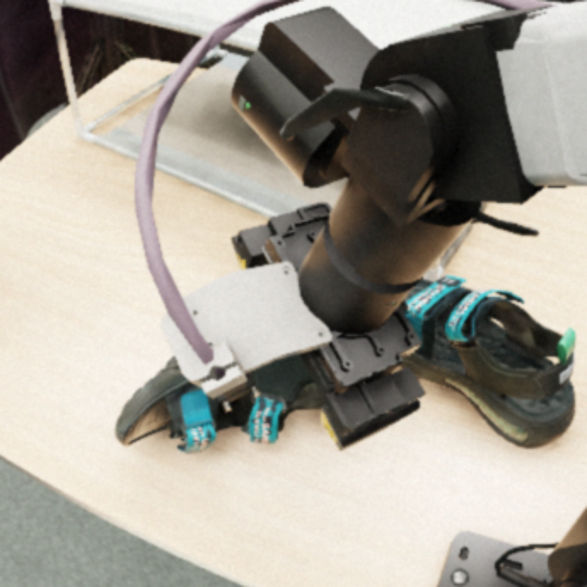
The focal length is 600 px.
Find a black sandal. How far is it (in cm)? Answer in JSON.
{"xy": [490, 372], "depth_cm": 42.7}
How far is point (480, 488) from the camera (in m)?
0.420
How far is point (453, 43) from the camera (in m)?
0.171
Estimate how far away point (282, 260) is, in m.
0.334
